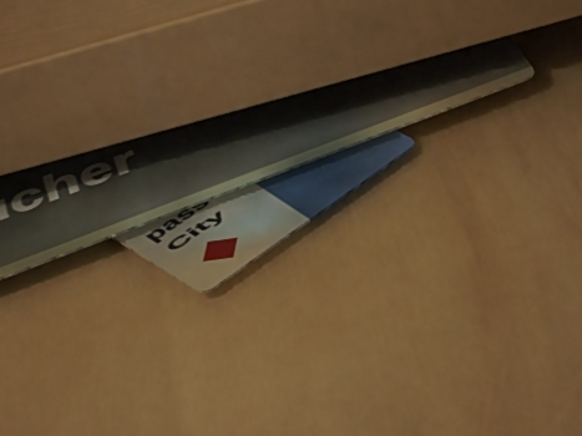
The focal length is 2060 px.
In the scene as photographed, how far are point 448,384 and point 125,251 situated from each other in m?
0.08

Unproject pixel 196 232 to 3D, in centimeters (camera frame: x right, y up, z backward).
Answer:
(-1.8, -0.3, -39.5)

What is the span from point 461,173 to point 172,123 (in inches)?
2.28

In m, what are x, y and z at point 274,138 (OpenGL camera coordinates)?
(-0.003, 0.016, -0.408)

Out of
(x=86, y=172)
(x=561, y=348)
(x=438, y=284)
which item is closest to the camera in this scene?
(x=561, y=348)

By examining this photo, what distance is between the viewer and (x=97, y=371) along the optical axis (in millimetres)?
373

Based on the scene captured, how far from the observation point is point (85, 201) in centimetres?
40.9

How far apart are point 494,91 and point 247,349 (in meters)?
0.08

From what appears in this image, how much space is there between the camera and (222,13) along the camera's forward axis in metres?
0.39

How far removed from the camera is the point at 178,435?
1.157 ft

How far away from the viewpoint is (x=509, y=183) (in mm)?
384

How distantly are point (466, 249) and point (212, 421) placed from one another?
0.187 feet

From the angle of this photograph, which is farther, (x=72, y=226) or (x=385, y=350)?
(x=72, y=226)

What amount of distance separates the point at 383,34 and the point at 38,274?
8.2cm

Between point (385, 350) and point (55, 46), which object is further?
point (55, 46)

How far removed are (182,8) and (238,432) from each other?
0.294 feet

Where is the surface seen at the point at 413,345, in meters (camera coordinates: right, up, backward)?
(0.021, -0.022, -0.355)

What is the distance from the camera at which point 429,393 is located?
344 millimetres

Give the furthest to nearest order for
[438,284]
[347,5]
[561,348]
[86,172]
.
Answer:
[86,172] > [347,5] > [438,284] > [561,348]

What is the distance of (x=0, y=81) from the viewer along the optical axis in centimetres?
39.5

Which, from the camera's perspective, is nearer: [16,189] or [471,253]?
[471,253]

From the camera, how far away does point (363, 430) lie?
0.34 m

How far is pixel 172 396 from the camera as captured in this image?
36.1 cm
